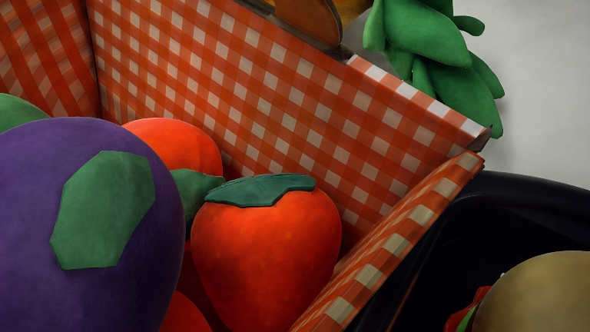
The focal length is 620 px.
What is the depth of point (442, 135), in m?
0.174
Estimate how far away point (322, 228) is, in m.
0.184
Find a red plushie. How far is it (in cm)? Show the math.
Location: (281, 253)
Opposite edges: (192, 252), (338, 252)
Size in pixels = 338 − 192 = 146 px
Real size ≈ 4.6 cm
Depth = focal length × real size ÷ size in pixels = 620 × 4.6 ÷ 146 = 19.5 cm
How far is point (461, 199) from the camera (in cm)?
23.5
